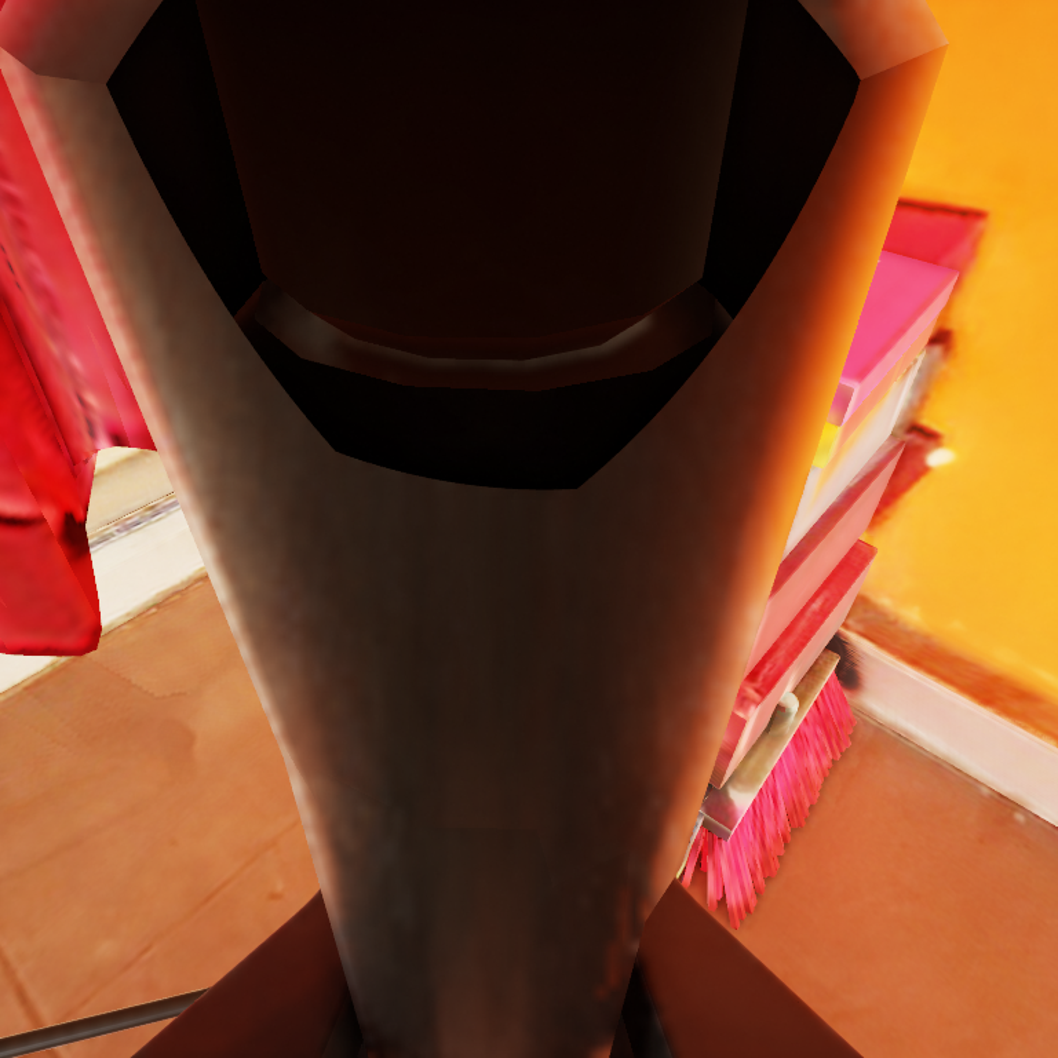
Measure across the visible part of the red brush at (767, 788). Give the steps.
True span: about 27.2 cm
Opposite edges: (708, 893), (834, 672)
Apparent span = sqrt((834 - 708)^2 + (893 - 672)^2) = 254 px
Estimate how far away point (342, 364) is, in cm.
2.2
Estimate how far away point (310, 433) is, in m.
0.017
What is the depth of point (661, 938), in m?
0.064
